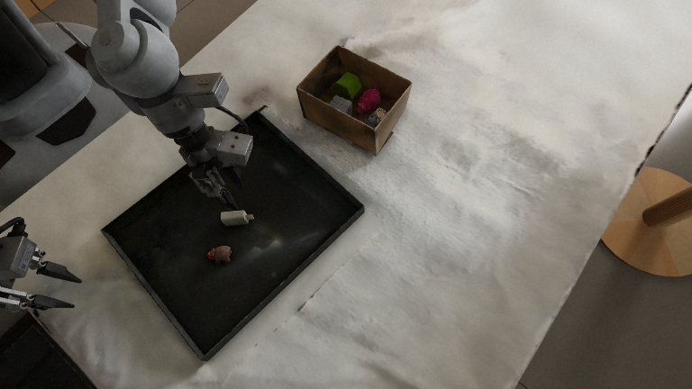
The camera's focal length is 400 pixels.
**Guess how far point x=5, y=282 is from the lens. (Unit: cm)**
Estimated at 52.1 cm.

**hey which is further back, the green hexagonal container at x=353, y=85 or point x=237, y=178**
The green hexagonal container at x=353, y=85, it's more distant.

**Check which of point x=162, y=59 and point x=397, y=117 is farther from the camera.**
Point x=397, y=117 is the farther one.

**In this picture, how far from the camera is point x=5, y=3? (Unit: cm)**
Depth: 79.6 cm.

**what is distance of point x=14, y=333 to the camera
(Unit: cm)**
Maybe 109.7 cm.

